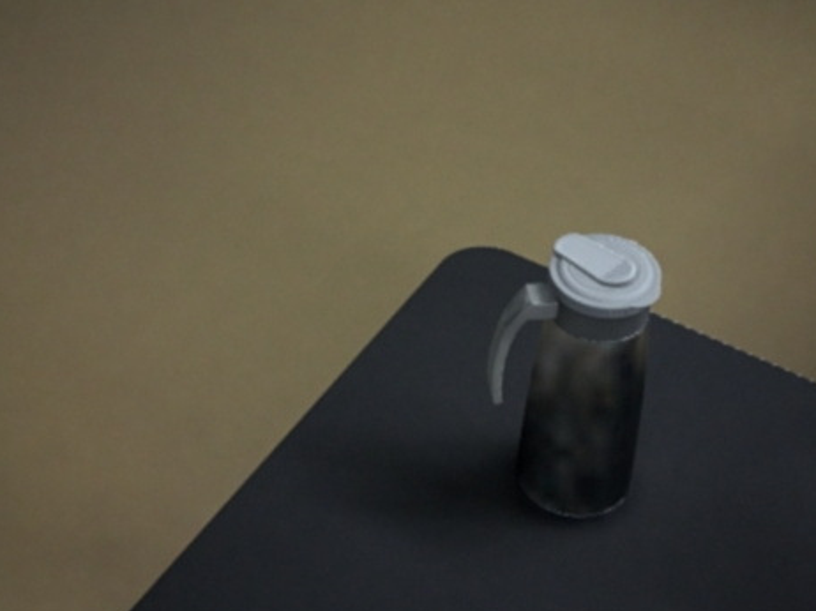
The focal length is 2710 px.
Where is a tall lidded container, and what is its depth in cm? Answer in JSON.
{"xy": [578, 465], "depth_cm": 217.2}
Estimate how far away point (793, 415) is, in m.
2.327
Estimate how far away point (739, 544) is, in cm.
221.2
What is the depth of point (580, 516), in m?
2.211
